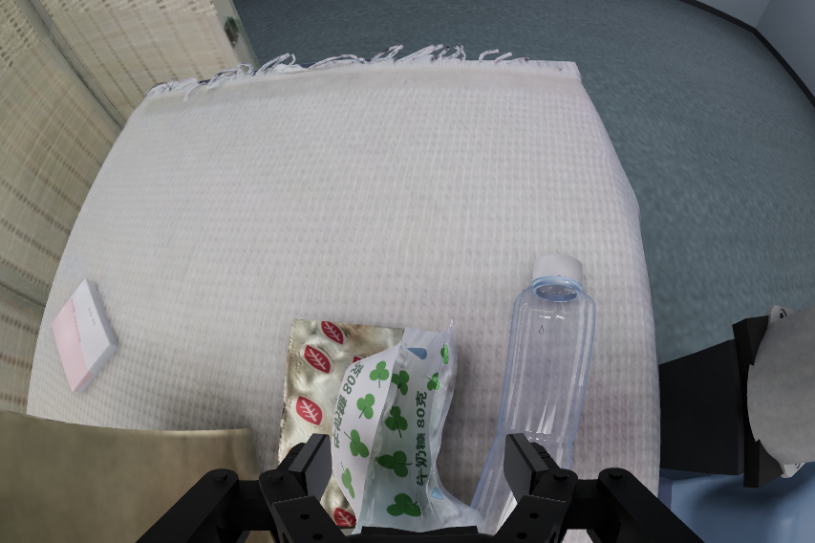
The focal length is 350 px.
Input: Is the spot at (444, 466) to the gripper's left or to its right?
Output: right
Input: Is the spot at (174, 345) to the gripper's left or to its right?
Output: left
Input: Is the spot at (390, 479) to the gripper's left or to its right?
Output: left
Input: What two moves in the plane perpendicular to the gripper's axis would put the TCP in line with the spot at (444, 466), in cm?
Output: right by 2.0 cm and down by 5.9 cm
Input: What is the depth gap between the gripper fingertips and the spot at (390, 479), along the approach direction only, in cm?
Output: 1.4 cm
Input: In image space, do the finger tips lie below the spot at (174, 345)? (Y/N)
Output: Y
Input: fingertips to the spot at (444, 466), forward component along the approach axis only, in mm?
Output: 89 mm
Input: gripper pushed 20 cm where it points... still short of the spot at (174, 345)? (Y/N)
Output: N
